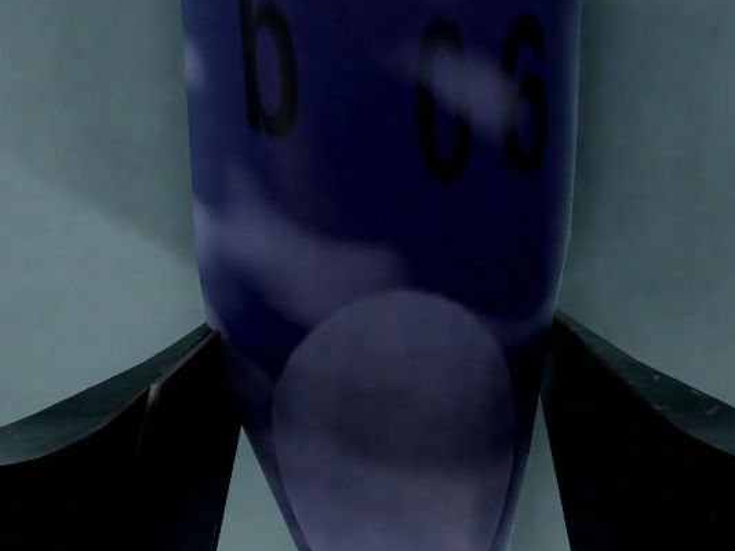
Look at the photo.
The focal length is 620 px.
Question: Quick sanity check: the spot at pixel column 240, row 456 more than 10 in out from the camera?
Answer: Nope

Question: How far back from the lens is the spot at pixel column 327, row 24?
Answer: The spot at pixel column 327, row 24 sits about 0.086 m away.

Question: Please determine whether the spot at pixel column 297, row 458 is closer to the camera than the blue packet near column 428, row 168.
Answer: Nope

